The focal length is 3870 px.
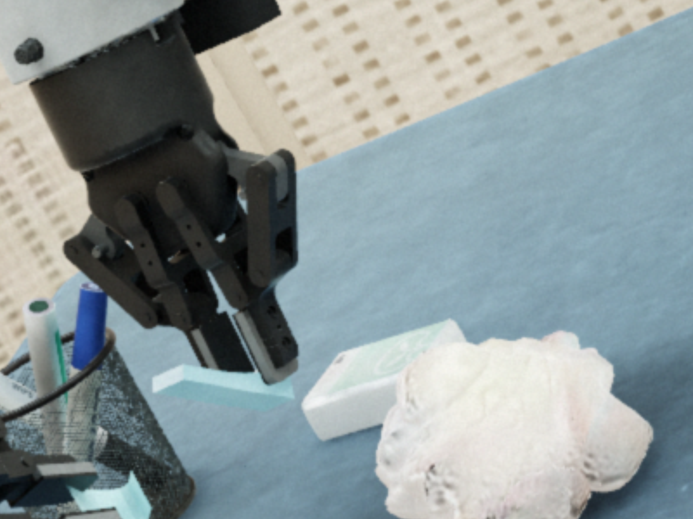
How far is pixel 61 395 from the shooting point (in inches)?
76.20

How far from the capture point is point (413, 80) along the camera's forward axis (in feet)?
8.829

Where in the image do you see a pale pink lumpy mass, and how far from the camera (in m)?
(537, 402), 1.692 m

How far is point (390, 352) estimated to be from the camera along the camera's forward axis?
77.34 inches

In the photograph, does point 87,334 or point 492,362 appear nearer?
point 492,362

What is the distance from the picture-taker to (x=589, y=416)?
1.701 meters

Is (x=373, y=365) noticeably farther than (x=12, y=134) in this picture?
No

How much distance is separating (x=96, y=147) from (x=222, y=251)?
76mm

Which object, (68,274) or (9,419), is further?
(68,274)

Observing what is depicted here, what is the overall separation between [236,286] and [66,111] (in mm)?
112

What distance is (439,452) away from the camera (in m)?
1.687

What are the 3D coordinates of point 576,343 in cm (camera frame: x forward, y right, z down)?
(175.4, 10.4, 3.8)

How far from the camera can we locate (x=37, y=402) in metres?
1.933

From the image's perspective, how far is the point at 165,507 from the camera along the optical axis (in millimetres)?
1970

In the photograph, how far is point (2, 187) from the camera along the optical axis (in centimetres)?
269.8

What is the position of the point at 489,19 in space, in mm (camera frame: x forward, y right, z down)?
(2675, 99, -166)

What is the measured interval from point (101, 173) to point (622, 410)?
0.272m

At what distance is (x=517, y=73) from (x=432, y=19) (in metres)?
0.070
